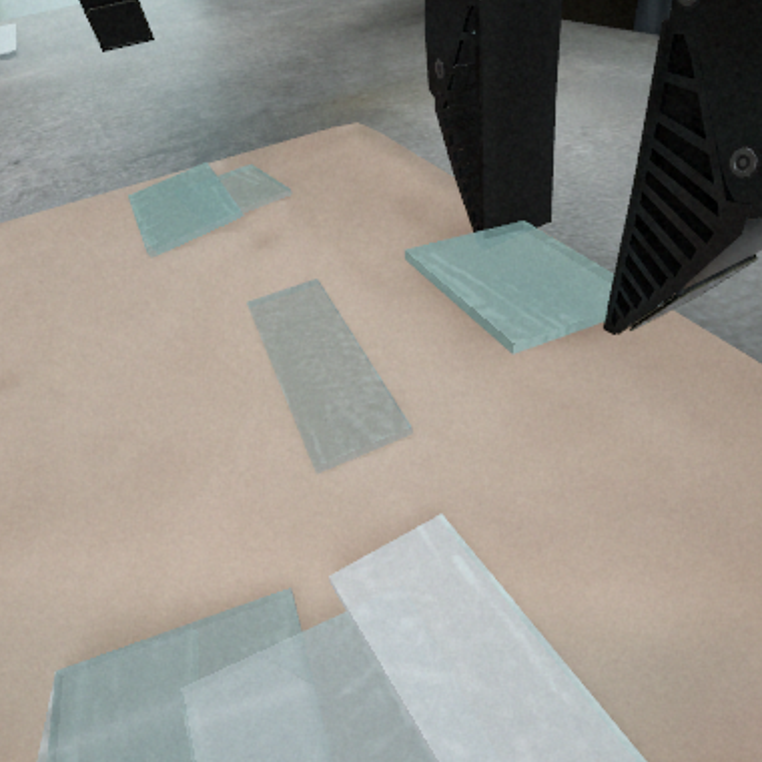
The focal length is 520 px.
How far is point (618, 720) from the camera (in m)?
0.09
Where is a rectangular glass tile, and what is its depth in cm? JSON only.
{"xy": [361, 412], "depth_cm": 14.2}
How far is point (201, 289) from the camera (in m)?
0.20
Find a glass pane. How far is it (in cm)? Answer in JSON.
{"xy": [562, 291], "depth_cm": 13.6}
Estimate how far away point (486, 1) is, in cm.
12.3
